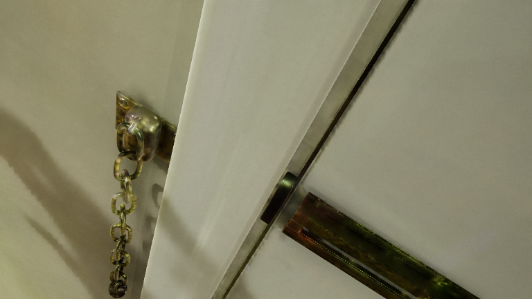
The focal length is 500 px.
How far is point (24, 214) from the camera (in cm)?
41.2
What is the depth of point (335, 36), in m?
0.137
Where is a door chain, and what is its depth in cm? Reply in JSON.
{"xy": [116, 286], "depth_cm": 35.8}
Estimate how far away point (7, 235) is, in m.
0.484
